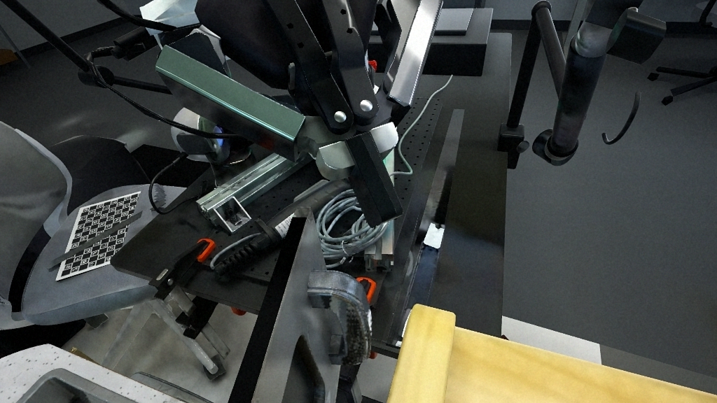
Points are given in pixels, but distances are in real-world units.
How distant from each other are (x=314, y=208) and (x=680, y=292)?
1378 millimetres

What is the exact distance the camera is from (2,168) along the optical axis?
87.8cm

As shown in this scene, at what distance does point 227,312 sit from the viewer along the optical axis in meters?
1.250

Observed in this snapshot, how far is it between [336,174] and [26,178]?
1.214 metres

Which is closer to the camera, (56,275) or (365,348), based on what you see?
(365,348)

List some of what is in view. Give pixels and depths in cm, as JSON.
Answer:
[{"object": "microwave door", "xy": [331, 323], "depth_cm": 26.1}, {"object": "coiled gray cable", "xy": [381, 229], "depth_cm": 45.0}, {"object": "calibration chart", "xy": [108, 213], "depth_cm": 102.2}, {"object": "dark grey strip", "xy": [131, 220], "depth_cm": 98.8}]

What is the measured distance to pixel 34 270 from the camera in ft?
2.970

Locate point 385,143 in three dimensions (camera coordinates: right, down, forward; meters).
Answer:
(0.011, -0.024, 0.137)

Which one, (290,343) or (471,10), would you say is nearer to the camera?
(290,343)

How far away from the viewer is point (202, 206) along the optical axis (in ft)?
1.821

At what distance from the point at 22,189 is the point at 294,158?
1177 millimetres

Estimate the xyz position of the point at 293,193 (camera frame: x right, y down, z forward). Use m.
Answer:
(-0.120, -0.015, 0.610)

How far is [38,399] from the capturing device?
54.3 centimetres

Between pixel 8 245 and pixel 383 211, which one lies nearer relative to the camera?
pixel 383 211

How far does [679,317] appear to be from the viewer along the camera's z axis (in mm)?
1092

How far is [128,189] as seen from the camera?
112.2 centimetres

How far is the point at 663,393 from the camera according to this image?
0.088m

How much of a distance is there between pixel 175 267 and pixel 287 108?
0.429m
